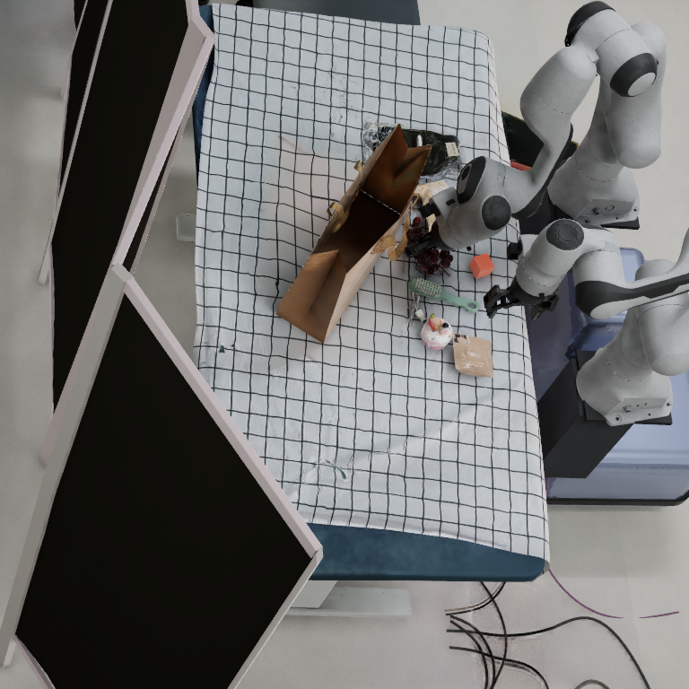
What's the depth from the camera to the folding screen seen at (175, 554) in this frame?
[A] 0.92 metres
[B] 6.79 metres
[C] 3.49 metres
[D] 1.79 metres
C
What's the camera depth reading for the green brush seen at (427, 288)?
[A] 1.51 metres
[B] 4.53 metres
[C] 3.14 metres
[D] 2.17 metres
B
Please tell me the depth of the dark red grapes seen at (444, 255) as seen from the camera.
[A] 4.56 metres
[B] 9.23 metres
A
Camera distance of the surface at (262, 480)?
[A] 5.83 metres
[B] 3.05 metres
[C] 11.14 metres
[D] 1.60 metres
B
